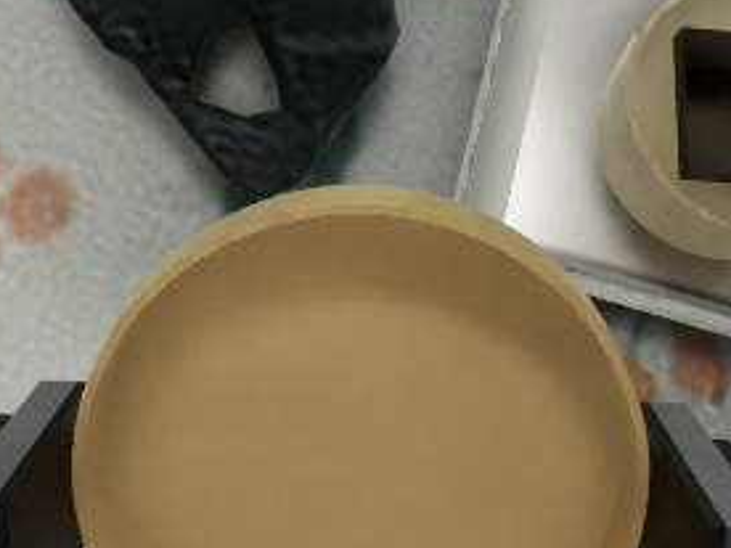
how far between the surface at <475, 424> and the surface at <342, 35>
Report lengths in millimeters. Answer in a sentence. distance from the surface at <475, 424> to the surface at <342, 35> is roughly 150 millimeters
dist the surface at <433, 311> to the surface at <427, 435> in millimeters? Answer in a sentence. The surface at <427, 435> lies at a distance from the surface at <433, 311> of about 18 millimeters.
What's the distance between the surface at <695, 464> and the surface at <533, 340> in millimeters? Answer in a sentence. A string stretched from the surface at <695, 464> to the surface at <533, 340> would measure 26 millimeters.
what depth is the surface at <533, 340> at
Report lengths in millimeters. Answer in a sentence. In this image, the depth of the surface at <533, 340> is roughly 143 millimeters.
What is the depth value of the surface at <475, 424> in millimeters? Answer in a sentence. The camera is separated from the surface at <475, 424> by 146 millimeters.
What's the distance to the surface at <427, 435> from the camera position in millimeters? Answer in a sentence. The surface at <427, 435> sits 147 millimeters from the camera.
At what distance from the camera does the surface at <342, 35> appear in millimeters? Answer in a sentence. The depth of the surface at <342, 35> is 270 millimeters.
